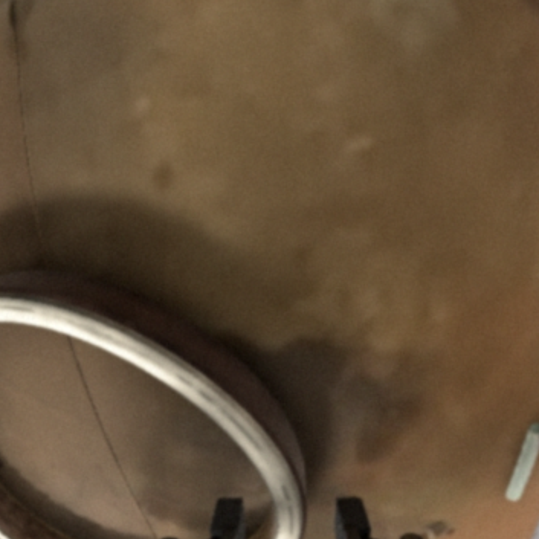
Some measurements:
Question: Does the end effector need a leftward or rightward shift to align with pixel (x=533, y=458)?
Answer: right

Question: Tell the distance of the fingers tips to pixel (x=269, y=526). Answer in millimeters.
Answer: about 19 millimeters

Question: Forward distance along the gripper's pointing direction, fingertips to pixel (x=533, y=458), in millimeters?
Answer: about 6 millimeters

